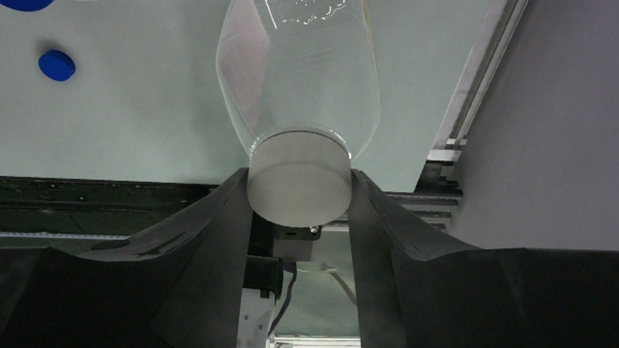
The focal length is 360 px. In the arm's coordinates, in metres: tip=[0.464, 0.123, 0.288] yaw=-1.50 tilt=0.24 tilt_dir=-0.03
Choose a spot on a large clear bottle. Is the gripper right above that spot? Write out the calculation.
Large clear bottle: pixel (314, 83)
Going straight down, the gripper lands at: (300, 1)
Gap right in the image ≈ 0.006 m
Gap up in the image ≈ 0.025 m, ignoring height (the point only appears below the landing spot because of the viewpoint)
Image right, in the arm's axes = (cos(yaw), sin(yaw)) = (cos(-1.50), sin(-1.50)) = (0.071, -0.997)
Image up, in the arm's axes = (-sin(yaw), cos(yaw)) = (0.997, 0.071)
Move = gap right × image right + gap up × image up = 0.006 × (0.071, -0.997) + 0.025 × (0.997, 0.071) = (0.025, -0.004) m
Goal = tip + move = (0.464, 0.123) + (0.025, -0.004) = (0.489, 0.119) m
Distance to move = √(0.025² + (-0.004)²) = 0.025 m
Lined up (within 0.02 m)? 0.025 ≥ 0.02, so no
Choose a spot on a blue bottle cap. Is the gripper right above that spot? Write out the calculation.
Blue bottle cap: pixel (64, 69)
Going straight down, the gripper lands at: (300, 1)
Gap right in the image ≈ -0.245 m
Gap up in the image ≈ -0.081 m
Image right, in the arm's axes = (cos(yaw), sin(yaw)) = (cos(-1.50), sin(-1.50)) = (0.071, -0.997)
Image up, in the arm's axes = (-sin(yaw), cos(yaw)) = (0.997, 0.071)
Move = gap right × image right + gap up × image up = -0.245 × (0.071, -0.997) + (-0.081) × (0.997, 0.071) = (-0.098, 0.239) m
Goal = tip + move = (0.464, 0.123) + (-0.098, 0.239) = (0.366, 0.362) m
Distance to move = √((-0.098)² + 0.239²) = 0.258 m
Lined up (within 0.02 m)? 0.258 ≥ 0.02, so no
